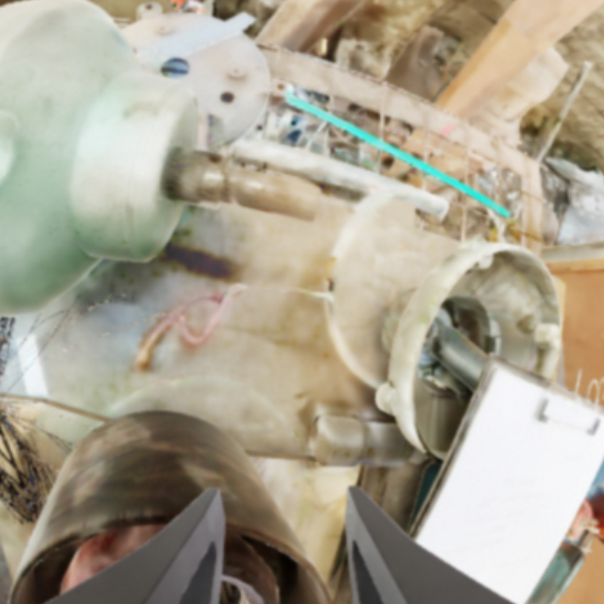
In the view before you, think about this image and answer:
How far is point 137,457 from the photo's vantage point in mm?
157

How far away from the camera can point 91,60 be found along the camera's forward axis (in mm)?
114

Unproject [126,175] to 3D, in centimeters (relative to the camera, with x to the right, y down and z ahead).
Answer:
(-6.0, -4.5, 12.0)

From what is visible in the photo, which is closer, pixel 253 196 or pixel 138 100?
pixel 138 100

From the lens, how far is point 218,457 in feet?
0.602

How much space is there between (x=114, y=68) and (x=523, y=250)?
0.245 metres

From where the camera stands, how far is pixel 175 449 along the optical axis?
172 millimetres

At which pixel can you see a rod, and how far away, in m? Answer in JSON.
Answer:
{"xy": [384, 187], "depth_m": 0.329}

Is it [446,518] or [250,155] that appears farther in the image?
[250,155]

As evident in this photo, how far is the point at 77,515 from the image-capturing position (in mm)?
110

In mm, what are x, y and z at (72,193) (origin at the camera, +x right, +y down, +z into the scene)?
(-82, -41, 120)

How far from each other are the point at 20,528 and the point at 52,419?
3.70 inches

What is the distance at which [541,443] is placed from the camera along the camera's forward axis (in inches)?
8.76

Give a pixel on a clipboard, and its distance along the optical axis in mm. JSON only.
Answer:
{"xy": [488, 528], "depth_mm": 215}

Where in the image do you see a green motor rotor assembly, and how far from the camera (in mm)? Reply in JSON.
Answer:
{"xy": [26, 92], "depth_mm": 97}

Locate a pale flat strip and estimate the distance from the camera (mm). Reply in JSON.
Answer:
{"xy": [183, 48], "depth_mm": 250}

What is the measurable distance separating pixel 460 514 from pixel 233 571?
14.7cm

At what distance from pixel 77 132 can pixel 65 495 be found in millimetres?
148

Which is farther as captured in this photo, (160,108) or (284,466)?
(284,466)

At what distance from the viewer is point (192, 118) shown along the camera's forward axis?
0.159 meters

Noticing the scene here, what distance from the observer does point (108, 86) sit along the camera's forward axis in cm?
12.0
